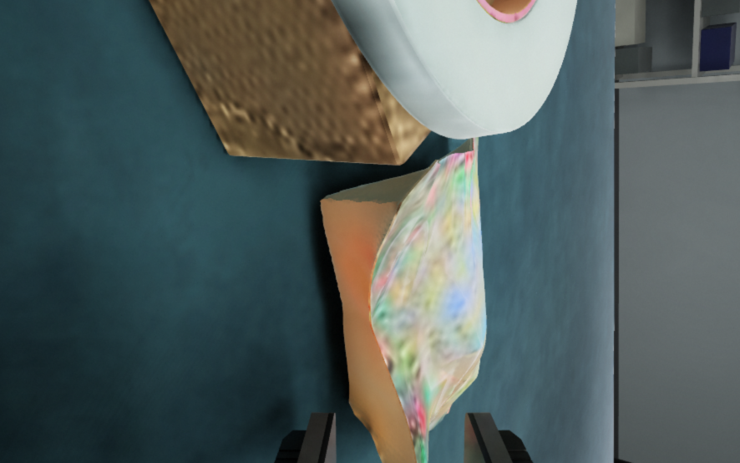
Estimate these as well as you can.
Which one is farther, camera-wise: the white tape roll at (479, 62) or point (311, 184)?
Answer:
point (311, 184)
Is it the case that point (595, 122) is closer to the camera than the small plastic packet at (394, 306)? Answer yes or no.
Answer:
no
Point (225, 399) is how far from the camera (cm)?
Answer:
15.8 centimeters
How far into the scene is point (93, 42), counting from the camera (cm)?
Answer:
12.0 centimeters
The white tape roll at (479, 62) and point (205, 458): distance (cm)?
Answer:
12.4 centimeters
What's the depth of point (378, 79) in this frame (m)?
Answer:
0.105 meters
